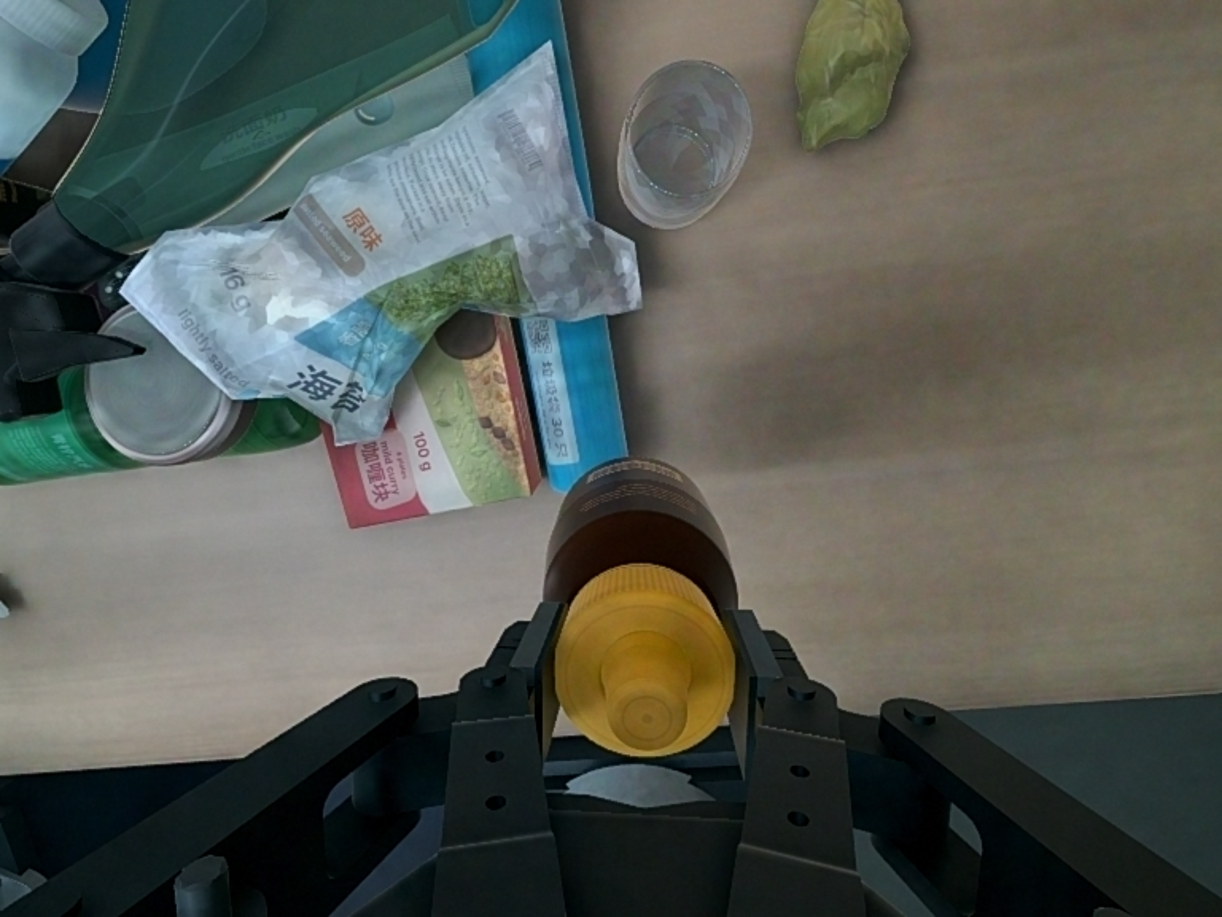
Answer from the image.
Let me know the length of the clear cup. Use centimetres.
7.2 centimetres.
Looking at the clear cup, how wide is it? Use centimetres.
4.8 centimetres.
How far off is the clear cup from whoever took this picture? Use centimetres.
29.1 centimetres.
